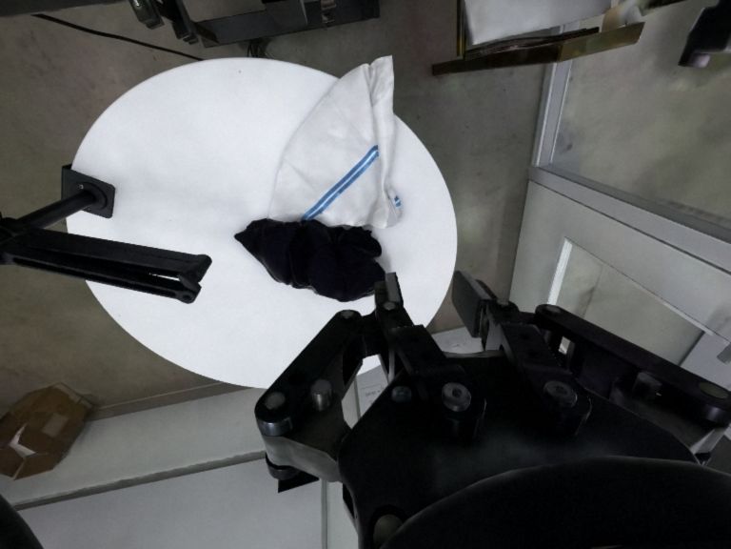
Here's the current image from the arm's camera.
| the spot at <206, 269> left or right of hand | left |
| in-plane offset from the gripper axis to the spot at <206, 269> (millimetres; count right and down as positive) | (-293, 106) |
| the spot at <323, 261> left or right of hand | left |
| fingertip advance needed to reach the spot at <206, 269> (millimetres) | 285 |
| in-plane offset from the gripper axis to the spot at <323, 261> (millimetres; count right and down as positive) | (-119, 141) |
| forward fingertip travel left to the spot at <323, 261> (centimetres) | 40.8 |
